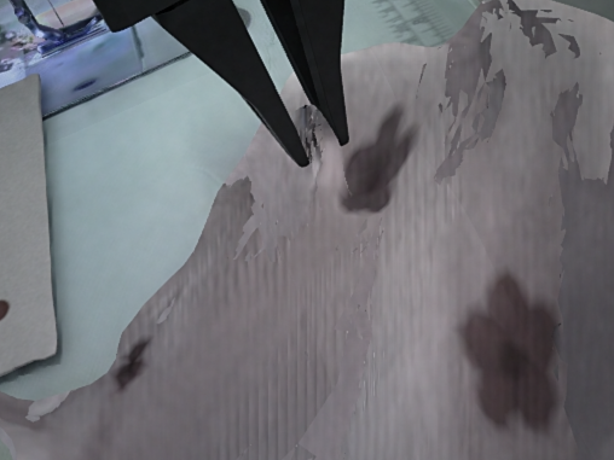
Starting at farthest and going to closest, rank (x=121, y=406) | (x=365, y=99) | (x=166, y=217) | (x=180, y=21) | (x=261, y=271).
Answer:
1. (x=166, y=217)
2. (x=365, y=99)
3. (x=261, y=271)
4. (x=121, y=406)
5. (x=180, y=21)

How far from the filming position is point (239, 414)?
10.86 inches

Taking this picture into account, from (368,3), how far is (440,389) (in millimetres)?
261

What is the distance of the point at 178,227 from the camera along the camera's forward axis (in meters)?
0.38

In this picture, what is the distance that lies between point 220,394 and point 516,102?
0.13m

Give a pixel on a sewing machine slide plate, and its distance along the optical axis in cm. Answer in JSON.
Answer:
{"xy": [105, 50], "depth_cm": 49.2}

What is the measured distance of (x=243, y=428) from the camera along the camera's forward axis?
0.894 ft

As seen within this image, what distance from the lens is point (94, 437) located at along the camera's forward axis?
0.27 meters

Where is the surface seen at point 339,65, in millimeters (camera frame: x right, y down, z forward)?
(10, -51, 283)

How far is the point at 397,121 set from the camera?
12.57 inches

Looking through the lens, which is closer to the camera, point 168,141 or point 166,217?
point 166,217

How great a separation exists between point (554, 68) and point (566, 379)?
10.0 centimetres

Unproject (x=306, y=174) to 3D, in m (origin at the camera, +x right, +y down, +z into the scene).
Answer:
(0.000, -0.019, 0.309)

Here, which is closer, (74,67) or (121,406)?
(121,406)

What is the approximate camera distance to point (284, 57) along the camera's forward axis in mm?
438

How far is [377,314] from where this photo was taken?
271 millimetres

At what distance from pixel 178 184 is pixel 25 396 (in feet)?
0.36

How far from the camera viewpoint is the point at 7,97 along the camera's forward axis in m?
0.48
